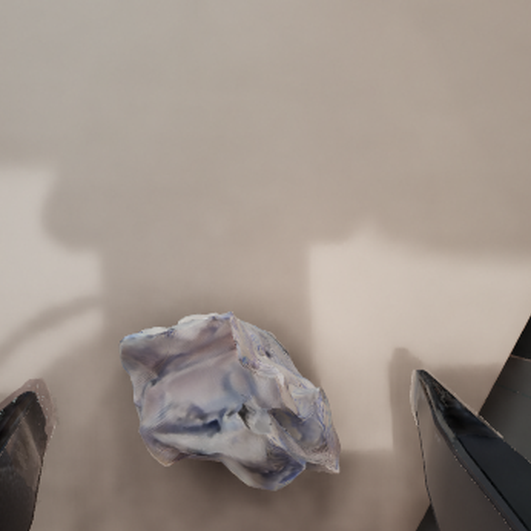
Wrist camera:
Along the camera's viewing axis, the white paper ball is 10 cm out.
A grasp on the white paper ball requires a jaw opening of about 4 cm.
